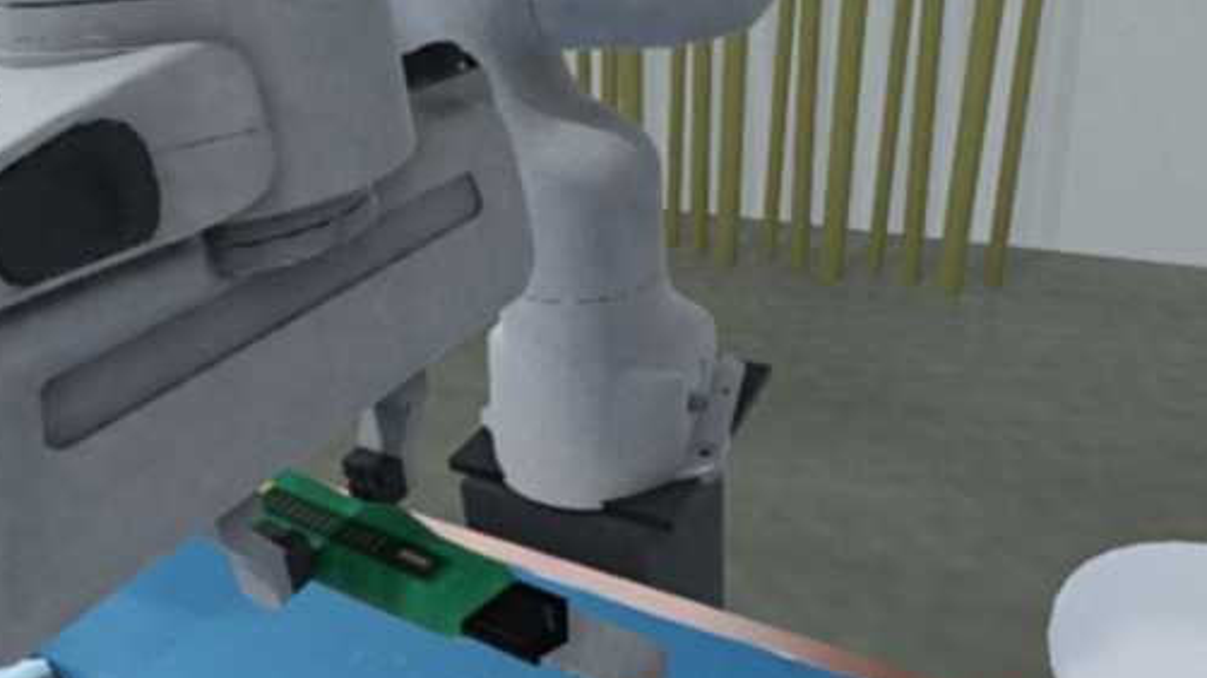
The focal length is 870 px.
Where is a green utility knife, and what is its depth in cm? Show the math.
Position in the image: (378, 551)
Endpoints: (447, 639), (484, 555)
Span in the image = sqrt((484 - 447)^2 + (639 - 555)^2) = 92 px
Actual span ≈ 2.4 cm
Depth = focal length * actual span / span in the image = 870 * 2.4 / 92 = 22.7 cm
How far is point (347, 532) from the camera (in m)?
0.259
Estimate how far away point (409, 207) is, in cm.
25.4
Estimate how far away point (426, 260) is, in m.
0.261
